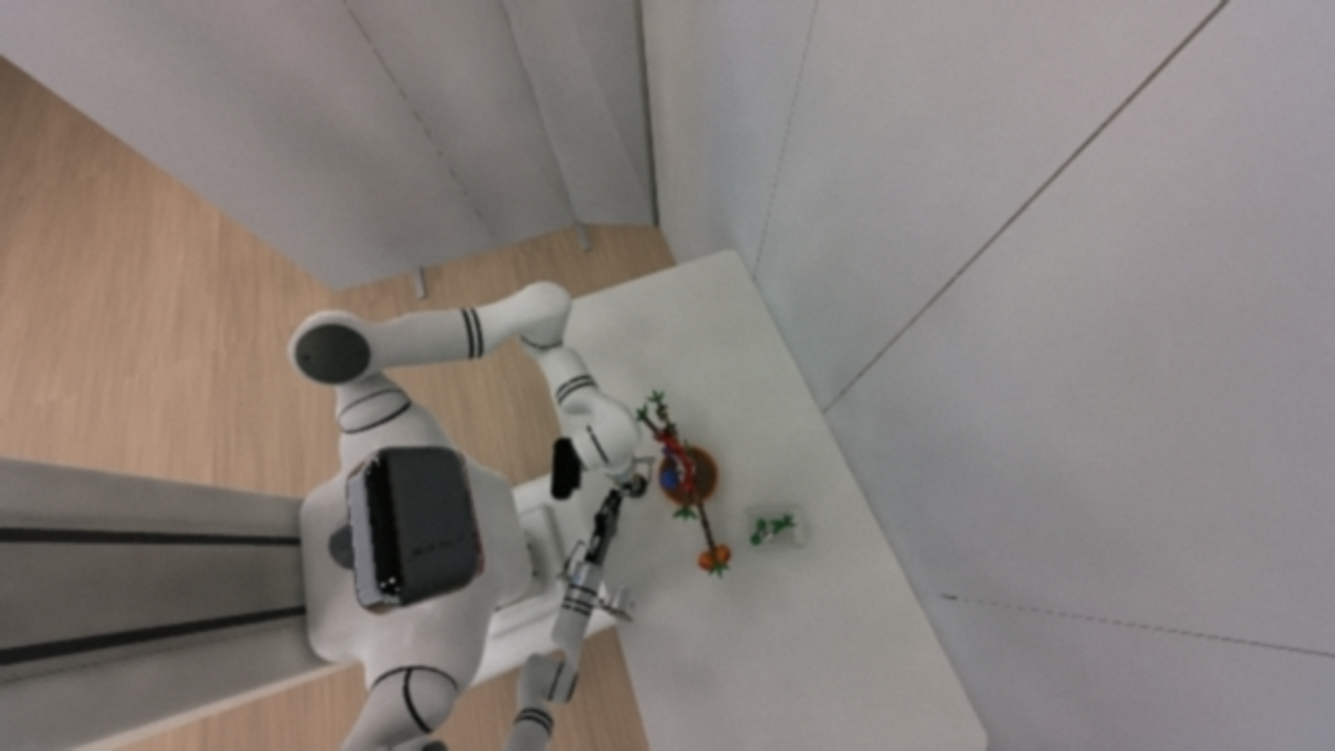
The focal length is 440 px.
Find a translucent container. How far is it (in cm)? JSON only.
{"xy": [787, 537], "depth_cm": 95.0}
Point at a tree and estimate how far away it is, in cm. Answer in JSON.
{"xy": [706, 474], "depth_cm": 97.1}
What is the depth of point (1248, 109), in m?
0.272
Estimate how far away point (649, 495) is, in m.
0.995
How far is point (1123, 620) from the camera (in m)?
0.472
